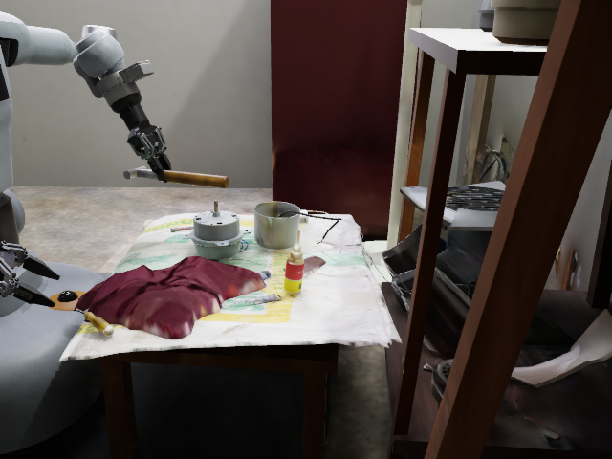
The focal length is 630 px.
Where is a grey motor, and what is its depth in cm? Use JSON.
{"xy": [209, 224], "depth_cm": 137.0}
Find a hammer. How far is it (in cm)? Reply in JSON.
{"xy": [198, 180], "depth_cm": 137.7}
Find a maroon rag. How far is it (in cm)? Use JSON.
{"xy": [131, 304], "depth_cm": 112.8}
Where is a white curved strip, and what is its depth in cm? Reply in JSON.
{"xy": [599, 346], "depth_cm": 120.3}
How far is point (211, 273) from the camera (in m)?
1.234
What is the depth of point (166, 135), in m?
2.993
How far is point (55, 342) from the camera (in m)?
1.244
